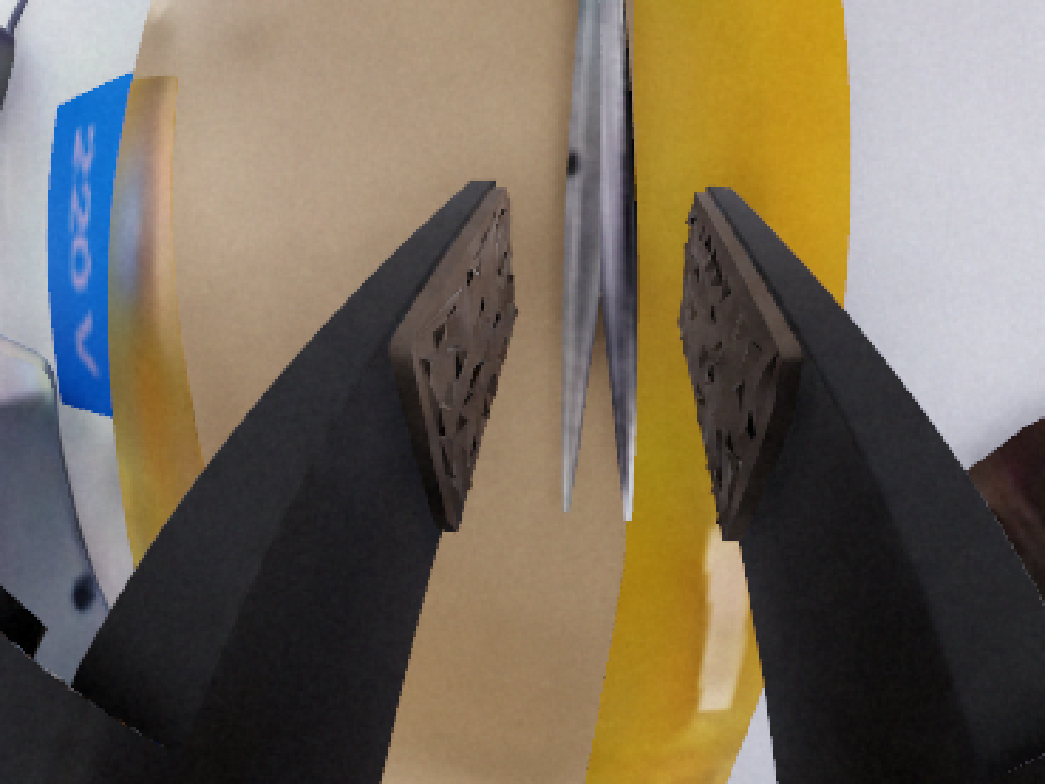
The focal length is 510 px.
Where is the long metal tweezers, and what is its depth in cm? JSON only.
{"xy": [598, 239], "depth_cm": 10.8}
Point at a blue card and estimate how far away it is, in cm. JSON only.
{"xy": [80, 196], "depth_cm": 11.3}
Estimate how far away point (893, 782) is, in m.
0.016
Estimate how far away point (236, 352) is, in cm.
11.9
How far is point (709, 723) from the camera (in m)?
0.134
